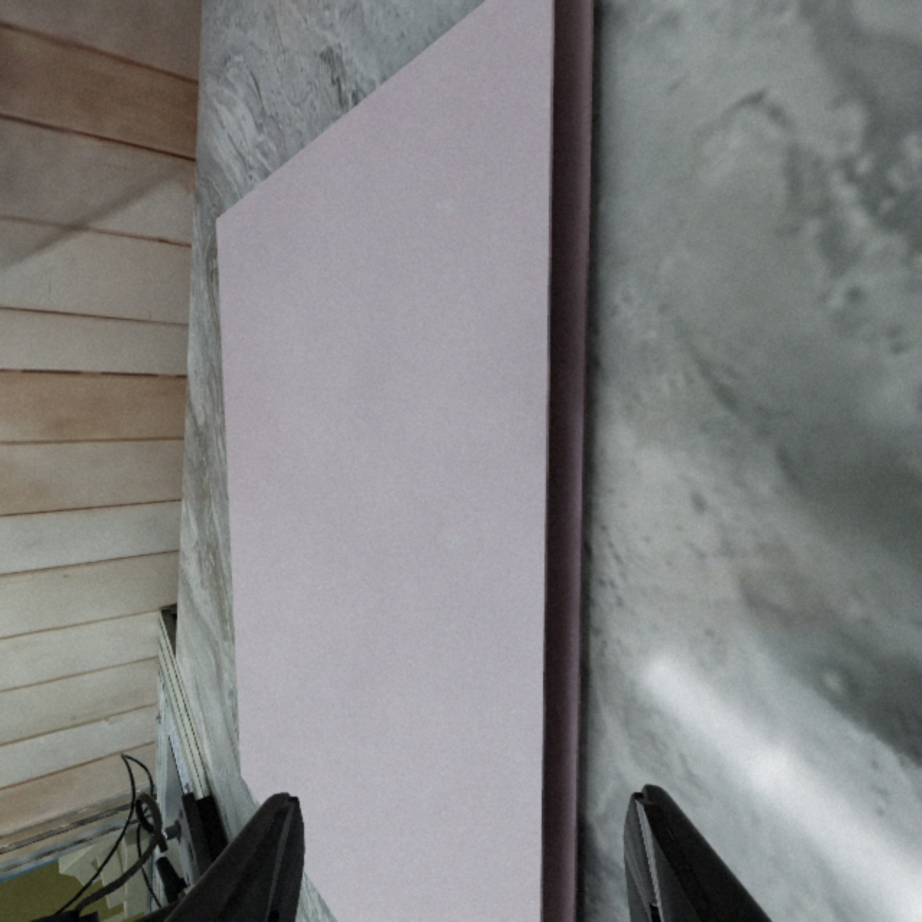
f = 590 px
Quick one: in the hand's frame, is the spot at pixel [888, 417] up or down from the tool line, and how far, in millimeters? up by 59
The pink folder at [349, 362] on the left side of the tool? Yep
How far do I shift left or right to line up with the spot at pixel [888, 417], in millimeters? right by 66
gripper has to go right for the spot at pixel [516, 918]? Yep
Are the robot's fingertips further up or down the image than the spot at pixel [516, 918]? Up
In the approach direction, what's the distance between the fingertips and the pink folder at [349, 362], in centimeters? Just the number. 13.2
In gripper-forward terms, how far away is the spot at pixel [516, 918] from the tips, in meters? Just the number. 0.033
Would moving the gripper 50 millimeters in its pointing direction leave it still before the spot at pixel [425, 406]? Yep
